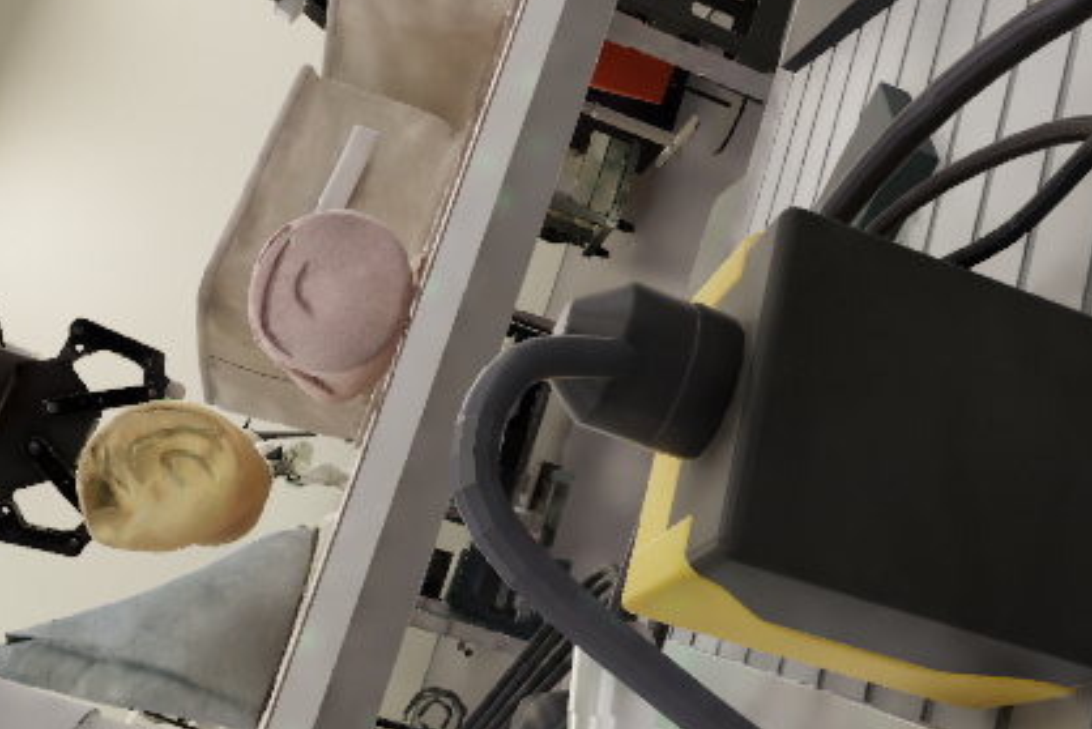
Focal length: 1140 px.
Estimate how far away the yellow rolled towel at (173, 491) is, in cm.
64.2
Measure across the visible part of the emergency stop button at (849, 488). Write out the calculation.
Physical size ~ 8.1 cm
Opposite edges: (800, 660), (917, 251)
Apparent size = sqrt((917 - 800)**2 + (660 - 251)**2) = 425 px
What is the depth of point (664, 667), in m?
0.162
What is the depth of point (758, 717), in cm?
31.2
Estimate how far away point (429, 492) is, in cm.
79.7
